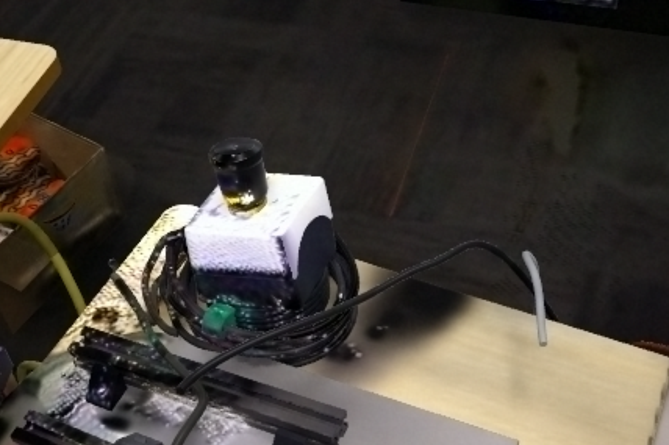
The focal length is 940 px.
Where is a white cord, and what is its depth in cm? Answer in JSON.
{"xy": [527, 258], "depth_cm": 63.6}
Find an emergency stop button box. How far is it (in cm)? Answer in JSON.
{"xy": [258, 244], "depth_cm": 61.1}
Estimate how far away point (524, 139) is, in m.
2.06
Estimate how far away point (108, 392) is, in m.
0.63
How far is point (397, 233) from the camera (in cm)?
189.3
